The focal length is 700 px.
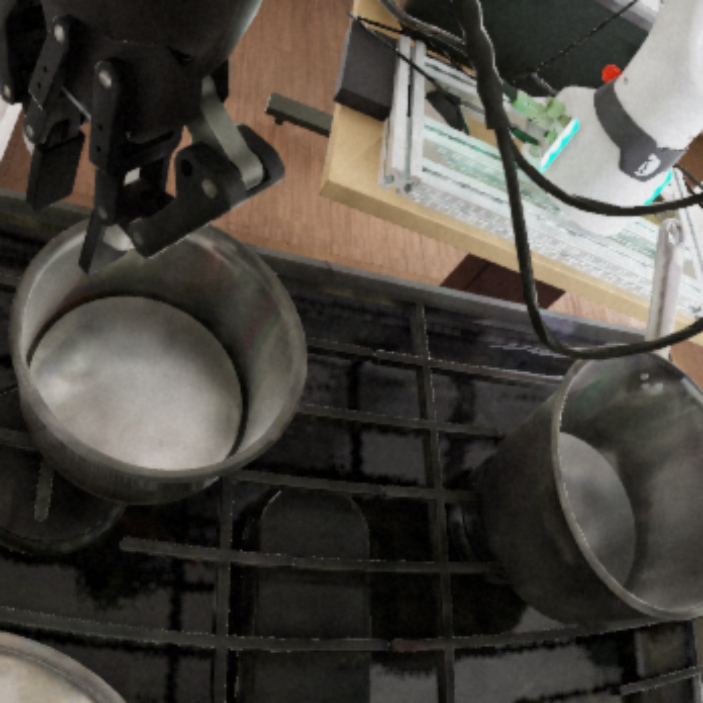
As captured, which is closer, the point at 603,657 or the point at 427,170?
the point at 603,657

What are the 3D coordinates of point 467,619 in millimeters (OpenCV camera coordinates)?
(91, 206, 510)

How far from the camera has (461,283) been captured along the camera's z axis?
3.208 ft

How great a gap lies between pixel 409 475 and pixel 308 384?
10.7 centimetres

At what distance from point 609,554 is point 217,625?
30.0 cm

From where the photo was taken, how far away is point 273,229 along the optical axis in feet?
5.833

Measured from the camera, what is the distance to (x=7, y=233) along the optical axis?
45.5 centimetres

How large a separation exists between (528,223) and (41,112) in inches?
25.19

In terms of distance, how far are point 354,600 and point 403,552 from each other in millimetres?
76

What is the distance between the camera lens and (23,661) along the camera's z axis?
1.021 feet

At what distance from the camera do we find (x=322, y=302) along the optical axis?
551mm

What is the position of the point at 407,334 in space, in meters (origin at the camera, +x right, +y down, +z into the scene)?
(0.046, -0.014, 0.583)

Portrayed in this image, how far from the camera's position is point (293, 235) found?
179.8 centimetres

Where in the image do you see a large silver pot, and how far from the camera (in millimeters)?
(621,491), 541 millimeters

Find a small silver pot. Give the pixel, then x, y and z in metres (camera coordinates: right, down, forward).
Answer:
(154, 346), at (-0.122, -0.002, 0.427)

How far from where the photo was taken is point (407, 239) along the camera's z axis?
1.971 m

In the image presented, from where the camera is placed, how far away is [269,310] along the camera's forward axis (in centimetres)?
40.0
